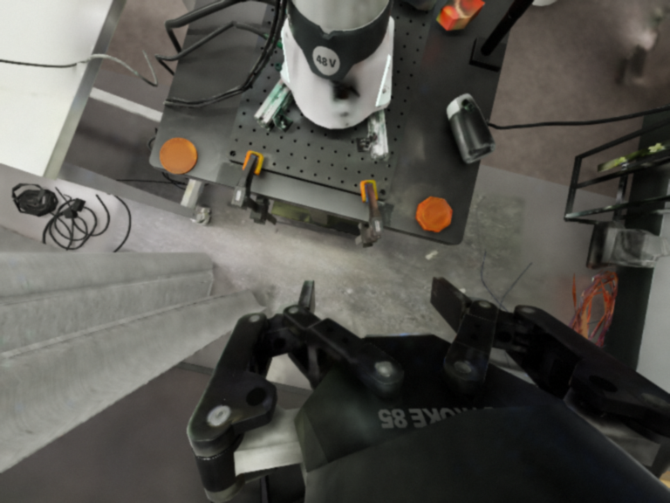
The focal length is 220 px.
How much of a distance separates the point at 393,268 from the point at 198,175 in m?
1.07

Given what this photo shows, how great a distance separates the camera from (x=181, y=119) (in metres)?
0.40

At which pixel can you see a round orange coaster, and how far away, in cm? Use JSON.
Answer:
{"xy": [186, 156], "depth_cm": 39.5}

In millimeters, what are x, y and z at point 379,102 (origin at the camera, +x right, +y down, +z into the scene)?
(72, -244, 355)

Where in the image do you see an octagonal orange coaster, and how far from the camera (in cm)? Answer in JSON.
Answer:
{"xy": [434, 214], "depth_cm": 40.2}

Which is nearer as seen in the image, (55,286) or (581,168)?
(55,286)

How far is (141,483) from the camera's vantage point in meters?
1.18

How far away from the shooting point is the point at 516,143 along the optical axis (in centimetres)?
131.2

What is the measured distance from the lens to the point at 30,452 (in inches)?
10.26

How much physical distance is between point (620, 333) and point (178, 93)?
86.80 inches

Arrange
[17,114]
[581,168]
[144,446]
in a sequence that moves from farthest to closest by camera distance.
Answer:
[581,168], [144,446], [17,114]

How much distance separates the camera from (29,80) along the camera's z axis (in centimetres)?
50.7

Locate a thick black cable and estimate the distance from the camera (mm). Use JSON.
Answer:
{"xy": [206, 10], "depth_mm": 371}

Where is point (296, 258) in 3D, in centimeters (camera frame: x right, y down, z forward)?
(-22.3, 4.3, 124.6)

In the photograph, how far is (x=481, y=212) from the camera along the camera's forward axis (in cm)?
129.0

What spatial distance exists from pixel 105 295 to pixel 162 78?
1347mm

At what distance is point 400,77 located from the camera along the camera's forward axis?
1.325ft

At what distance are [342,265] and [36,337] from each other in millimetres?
1050

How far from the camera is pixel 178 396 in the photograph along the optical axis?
3.935ft

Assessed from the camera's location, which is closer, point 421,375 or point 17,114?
point 421,375
